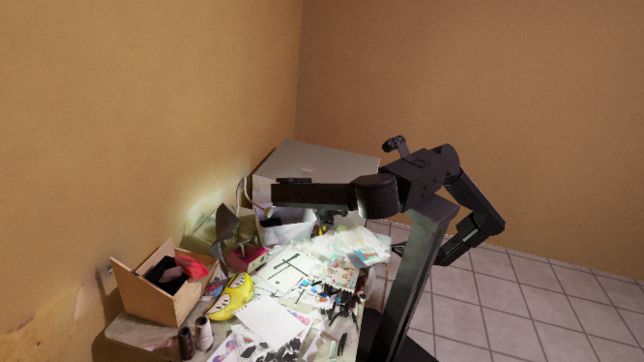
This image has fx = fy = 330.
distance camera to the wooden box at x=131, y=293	102.7 cm.
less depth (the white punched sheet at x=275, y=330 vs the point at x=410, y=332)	The white punched sheet at x=275, y=330.
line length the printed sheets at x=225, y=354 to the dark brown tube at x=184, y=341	13.2 cm.
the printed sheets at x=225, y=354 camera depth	98.2 cm.
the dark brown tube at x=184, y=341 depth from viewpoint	93.4 cm.
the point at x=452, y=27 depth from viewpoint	219.7 cm.
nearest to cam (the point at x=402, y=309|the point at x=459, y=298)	The point at x=402, y=309.
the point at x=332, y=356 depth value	103.3 cm.
